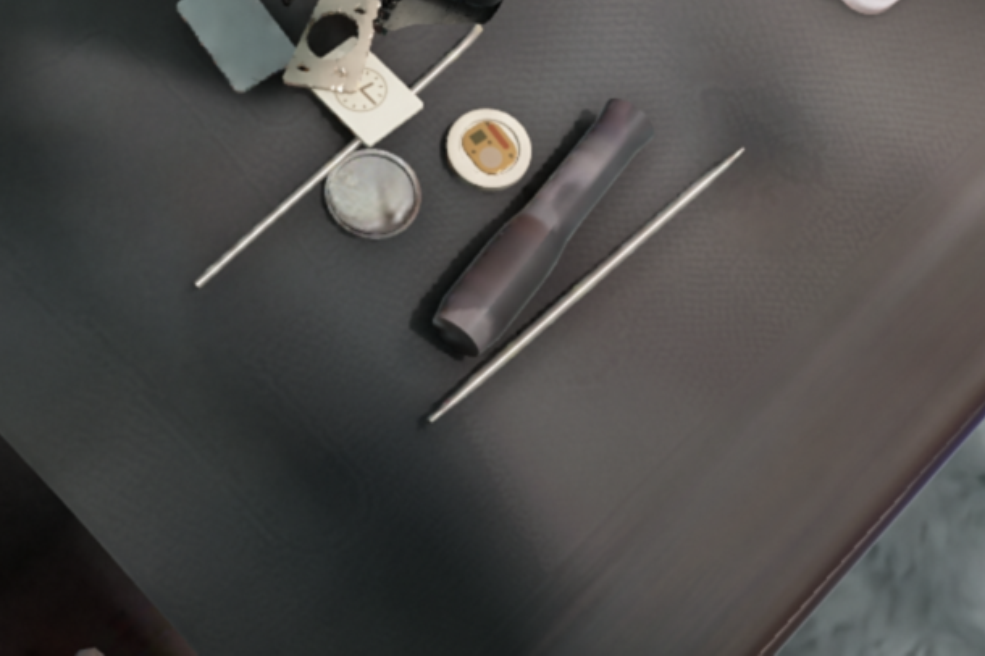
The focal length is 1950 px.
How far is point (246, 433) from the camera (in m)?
0.464
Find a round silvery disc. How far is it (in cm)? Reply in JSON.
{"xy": [365, 206], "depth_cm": 49.0}
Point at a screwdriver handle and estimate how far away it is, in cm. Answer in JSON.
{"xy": [499, 293], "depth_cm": 47.0}
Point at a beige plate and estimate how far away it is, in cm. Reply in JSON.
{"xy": [315, 65], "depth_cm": 49.9}
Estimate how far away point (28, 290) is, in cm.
46.9
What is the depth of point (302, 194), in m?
0.486
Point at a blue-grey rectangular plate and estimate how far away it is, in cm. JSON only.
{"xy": [239, 50], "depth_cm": 49.9}
